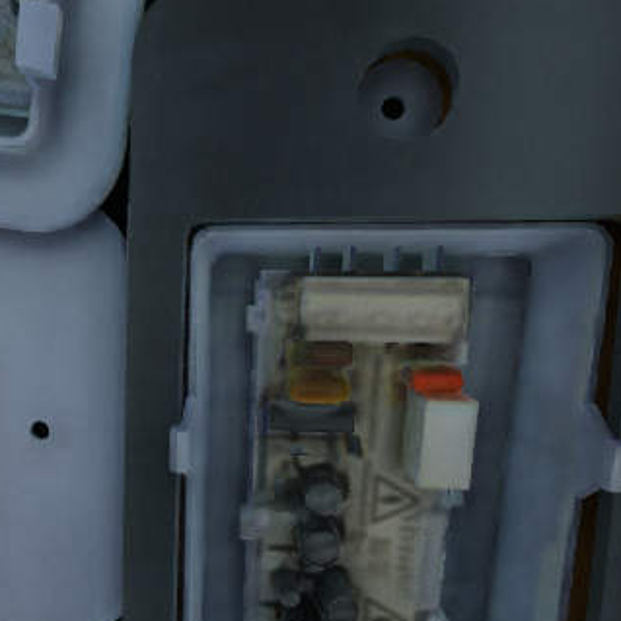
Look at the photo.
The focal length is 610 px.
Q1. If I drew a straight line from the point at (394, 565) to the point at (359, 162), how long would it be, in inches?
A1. 4

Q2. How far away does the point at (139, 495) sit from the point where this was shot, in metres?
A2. 0.11

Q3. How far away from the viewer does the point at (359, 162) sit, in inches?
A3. 5

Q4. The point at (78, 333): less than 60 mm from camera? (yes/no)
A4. No.

